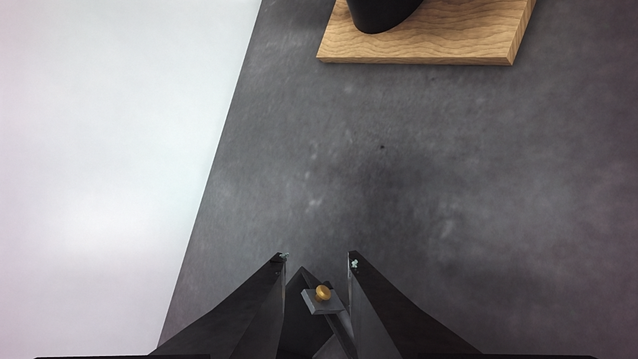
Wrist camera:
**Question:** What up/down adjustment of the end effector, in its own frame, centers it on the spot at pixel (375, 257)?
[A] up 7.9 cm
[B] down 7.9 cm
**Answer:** B

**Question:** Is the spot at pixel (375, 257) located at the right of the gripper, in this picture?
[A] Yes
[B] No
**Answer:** A

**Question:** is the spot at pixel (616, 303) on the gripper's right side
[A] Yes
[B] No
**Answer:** A

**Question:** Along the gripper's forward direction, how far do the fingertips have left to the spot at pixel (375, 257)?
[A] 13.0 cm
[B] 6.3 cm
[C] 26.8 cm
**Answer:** A

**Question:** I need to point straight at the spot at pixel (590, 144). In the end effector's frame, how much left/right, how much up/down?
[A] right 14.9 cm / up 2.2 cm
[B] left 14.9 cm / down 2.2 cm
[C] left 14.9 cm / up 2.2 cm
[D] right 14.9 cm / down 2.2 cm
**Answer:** A

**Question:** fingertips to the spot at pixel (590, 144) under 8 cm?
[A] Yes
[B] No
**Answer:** B

